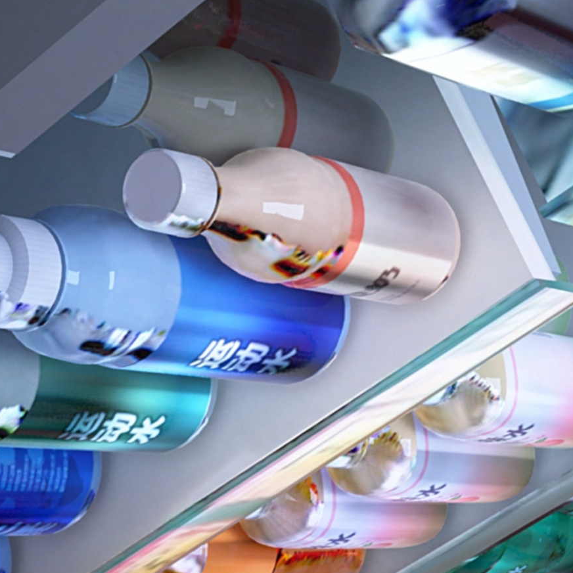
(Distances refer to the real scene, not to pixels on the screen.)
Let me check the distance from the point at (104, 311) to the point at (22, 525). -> 216 mm.
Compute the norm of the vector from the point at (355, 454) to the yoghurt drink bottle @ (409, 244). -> 258 mm.
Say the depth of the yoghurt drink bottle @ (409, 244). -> 841 mm.
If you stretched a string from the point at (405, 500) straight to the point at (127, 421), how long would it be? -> 285 mm.
